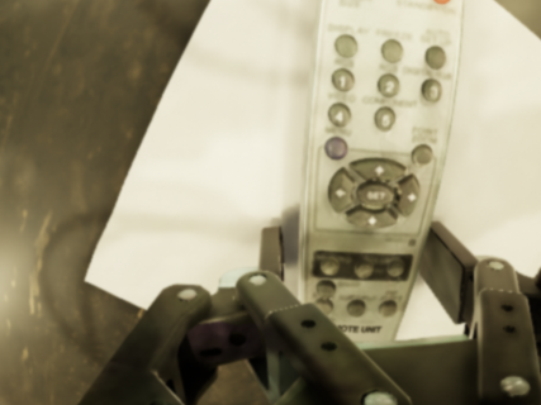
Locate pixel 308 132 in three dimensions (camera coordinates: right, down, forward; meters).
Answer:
(0.012, -0.022, 0.141)

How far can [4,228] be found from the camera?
16.9 centimetres

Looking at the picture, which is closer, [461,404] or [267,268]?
[461,404]

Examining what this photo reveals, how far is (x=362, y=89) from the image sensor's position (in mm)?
136

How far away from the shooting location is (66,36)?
145 mm

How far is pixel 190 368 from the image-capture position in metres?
0.12

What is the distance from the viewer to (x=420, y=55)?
132mm

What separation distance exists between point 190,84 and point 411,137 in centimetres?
7.3

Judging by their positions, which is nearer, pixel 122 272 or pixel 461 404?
pixel 461 404

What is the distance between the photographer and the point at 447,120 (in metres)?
0.14

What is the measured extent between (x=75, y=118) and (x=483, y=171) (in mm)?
150

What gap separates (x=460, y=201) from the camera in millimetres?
165

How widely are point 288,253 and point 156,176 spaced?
5.5 cm

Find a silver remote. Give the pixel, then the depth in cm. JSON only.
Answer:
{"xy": [408, 68], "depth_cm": 13.3}

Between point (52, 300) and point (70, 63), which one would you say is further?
point (52, 300)

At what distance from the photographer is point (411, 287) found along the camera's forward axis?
0.16 m

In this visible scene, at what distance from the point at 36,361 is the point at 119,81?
0.14m

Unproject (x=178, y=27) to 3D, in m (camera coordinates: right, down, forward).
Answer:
(-0.031, -0.058, 0.146)
